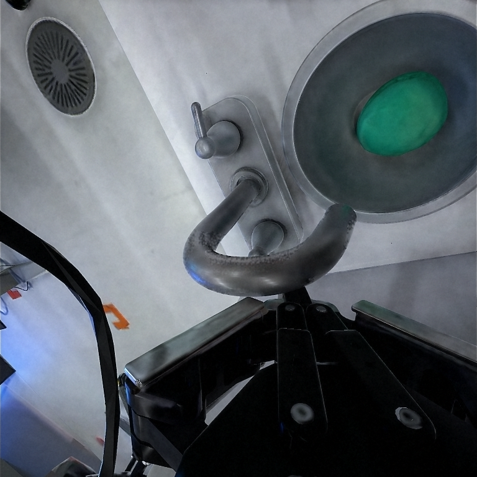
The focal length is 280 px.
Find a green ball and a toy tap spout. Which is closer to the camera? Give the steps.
Green ball: pixel (408, 95), depth ≈ 21.0 cm
Toy tap spout: pixel (247, 279), depth ≈ 12.8 cm
Compare the depths: 12.8 < 21.0
Closer to the camera: toy tap spout
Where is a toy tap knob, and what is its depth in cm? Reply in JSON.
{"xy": [225, 137], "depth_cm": 22.4}
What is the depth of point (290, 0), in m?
0.202
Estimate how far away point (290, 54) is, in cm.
21.8
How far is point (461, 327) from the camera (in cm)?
18.9
